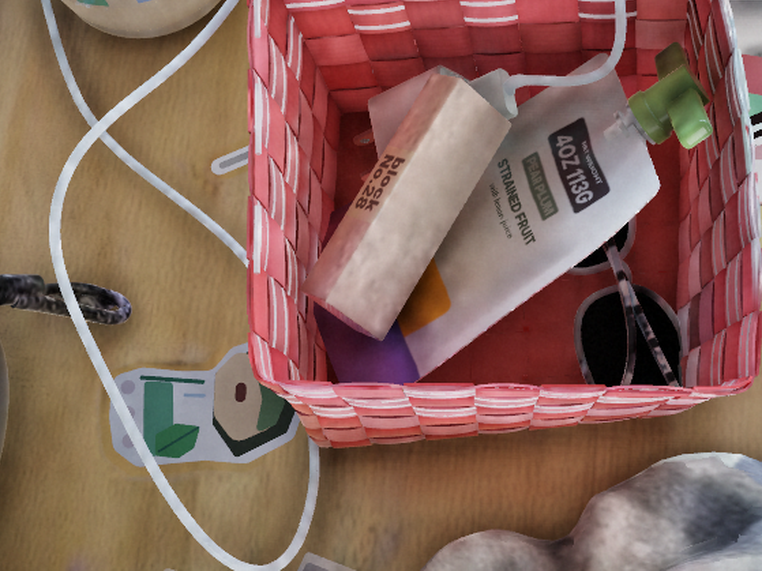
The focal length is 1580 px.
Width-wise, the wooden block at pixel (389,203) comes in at 2.8 centimeters.
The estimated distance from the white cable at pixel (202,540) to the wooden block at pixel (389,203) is 10.6 centimeters.
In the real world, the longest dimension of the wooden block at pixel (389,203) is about 7.7 centimeters.
